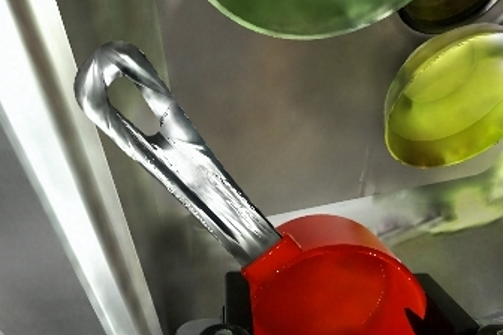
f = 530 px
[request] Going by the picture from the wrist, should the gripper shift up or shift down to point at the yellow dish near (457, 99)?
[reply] up
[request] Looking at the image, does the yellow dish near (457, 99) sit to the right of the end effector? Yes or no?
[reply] yes
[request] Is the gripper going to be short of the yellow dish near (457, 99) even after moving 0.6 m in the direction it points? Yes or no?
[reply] no
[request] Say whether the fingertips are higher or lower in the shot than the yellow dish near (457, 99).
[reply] lower
